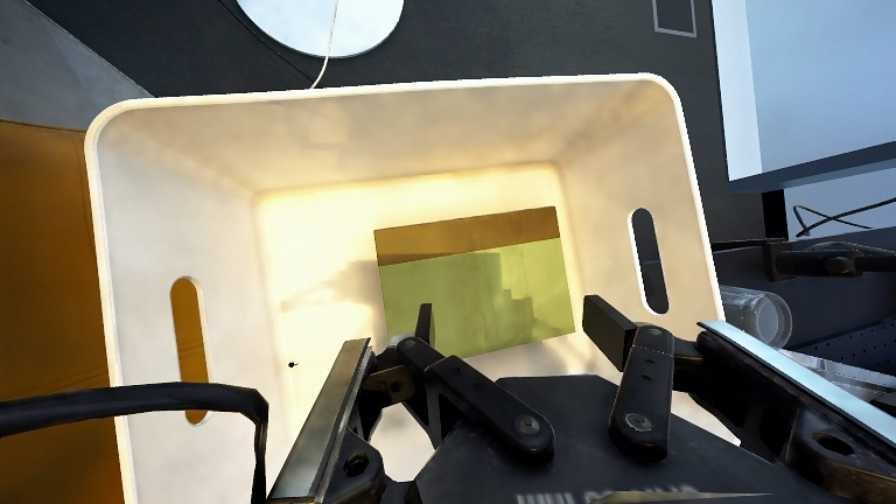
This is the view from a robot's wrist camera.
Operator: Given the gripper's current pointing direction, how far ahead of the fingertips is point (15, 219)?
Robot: approximately 44 mm
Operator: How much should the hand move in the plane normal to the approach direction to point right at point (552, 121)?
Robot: 60 mm right, 122 mm up
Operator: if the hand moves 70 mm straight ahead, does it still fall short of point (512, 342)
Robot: yep
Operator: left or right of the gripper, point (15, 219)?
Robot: left
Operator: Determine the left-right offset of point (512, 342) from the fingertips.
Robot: 35 mm right
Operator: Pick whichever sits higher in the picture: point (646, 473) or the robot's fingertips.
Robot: the robot's fingertips
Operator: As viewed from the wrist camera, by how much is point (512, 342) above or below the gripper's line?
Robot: 98 mm down
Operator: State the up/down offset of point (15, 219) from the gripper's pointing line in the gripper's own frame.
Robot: 44 mm up
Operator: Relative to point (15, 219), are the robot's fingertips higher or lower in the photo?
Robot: lower
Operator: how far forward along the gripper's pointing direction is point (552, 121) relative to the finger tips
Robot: approximately 126 mm
